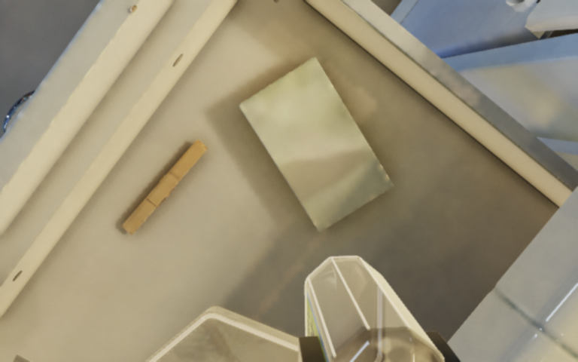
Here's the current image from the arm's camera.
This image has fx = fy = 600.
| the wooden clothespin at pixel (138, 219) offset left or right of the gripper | left 11 cm |
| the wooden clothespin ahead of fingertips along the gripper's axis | 24 cm |
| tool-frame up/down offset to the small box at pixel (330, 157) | up 3 cm |
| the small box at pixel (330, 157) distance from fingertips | 22 cm |
